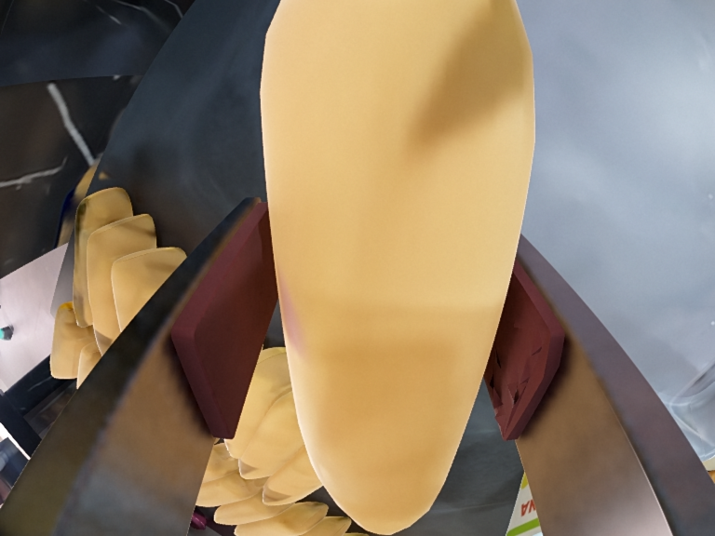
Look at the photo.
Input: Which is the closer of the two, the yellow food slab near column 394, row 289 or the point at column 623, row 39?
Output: the yellow food slab near column 394, row 289
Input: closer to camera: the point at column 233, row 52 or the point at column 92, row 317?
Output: the point at column 233, row 52
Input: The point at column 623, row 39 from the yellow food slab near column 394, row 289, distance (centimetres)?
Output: 18.4 centimetres
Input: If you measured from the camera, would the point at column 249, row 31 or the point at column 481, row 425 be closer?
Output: the point at column 249, row 31
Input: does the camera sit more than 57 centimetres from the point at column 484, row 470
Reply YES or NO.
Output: NO
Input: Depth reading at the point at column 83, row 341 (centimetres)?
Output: 26.8 centimetres
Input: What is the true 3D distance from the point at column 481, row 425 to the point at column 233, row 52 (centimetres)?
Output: 28.5 centimetres
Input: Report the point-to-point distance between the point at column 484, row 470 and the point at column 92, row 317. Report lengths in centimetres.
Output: 32.7 centimetres
